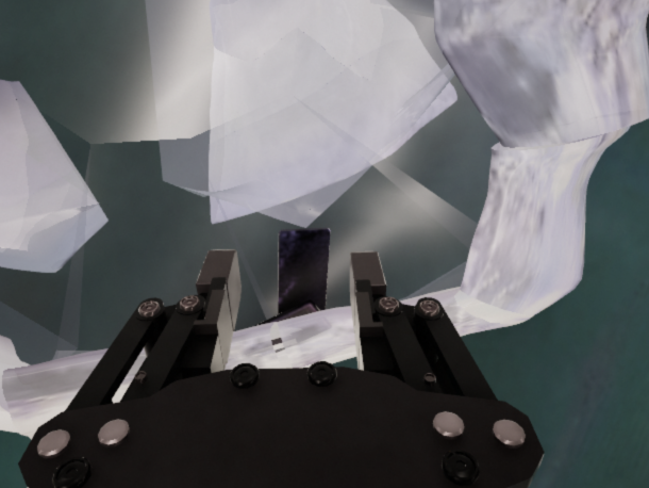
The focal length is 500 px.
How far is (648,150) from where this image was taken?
0.207 meters

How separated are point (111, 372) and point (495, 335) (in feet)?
0.477

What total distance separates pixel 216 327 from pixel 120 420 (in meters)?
0.033

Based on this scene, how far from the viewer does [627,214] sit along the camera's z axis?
20.4cm

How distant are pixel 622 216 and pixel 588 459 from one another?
3.73 inches

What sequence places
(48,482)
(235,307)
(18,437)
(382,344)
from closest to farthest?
(48,482) < (382,344) < (235,307) < (18,437)

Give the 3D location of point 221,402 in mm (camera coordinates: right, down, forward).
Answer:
(-20, 30, 97)

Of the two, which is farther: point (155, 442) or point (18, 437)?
point (18, 437)

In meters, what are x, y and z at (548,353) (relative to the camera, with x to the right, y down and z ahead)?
(0.087, 0.042, 0.198)

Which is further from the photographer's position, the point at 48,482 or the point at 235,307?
the point at 235,307

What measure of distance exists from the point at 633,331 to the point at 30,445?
205 millimetres

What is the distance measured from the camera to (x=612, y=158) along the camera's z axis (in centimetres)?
20.7

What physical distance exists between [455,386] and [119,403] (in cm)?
6.8

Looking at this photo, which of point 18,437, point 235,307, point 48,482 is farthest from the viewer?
point 18,437

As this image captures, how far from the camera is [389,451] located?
8.7 centimetres

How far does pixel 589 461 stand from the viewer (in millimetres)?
194

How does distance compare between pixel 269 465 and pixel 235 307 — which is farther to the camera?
pixel 235 307

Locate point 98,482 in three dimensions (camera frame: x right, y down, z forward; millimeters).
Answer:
(-37, 39, 83)

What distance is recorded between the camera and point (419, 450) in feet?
0.287

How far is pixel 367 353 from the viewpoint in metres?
0.118

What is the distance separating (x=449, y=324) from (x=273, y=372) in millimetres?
45

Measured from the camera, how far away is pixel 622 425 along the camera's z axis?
19.6 cm

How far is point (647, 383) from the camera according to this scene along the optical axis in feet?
0.648
